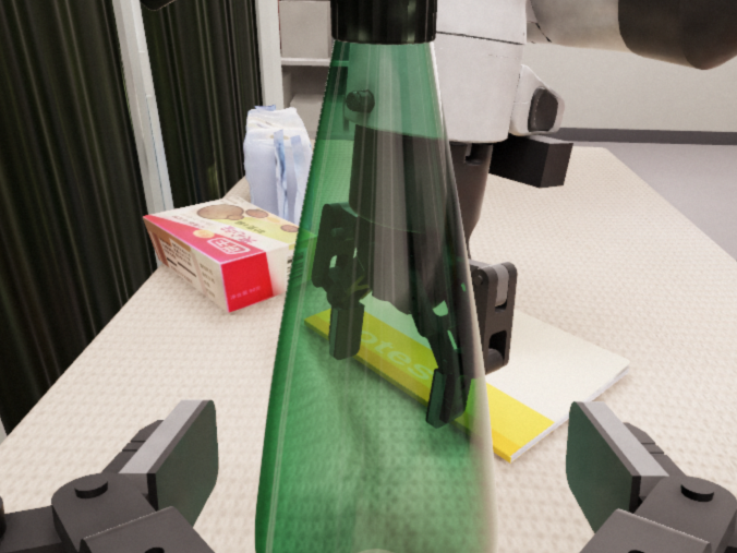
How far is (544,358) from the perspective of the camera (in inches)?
17.51

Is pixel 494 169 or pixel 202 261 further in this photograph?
pixel 202 261

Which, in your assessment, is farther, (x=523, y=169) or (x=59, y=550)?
(x=523, y=169)

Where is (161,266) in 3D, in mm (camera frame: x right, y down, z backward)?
(-205, -9, -604)

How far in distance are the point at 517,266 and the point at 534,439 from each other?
0.270 meters

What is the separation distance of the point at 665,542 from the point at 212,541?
0.281 meters

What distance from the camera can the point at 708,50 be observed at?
27.7 centimetres

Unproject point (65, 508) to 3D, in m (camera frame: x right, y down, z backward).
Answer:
(-0.048, 0.037, -0.095)

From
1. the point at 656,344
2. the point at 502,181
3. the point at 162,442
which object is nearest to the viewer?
the point at 162,442

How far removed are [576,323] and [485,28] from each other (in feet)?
1.014

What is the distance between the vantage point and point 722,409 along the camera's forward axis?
0.405 metres

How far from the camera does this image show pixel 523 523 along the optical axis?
1.047 ft

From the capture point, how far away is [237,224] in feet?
1.896

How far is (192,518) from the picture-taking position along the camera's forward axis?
12.8 centimetres

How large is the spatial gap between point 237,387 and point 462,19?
11.19 inches

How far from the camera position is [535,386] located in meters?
0.415

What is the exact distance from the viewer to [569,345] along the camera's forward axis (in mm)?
459

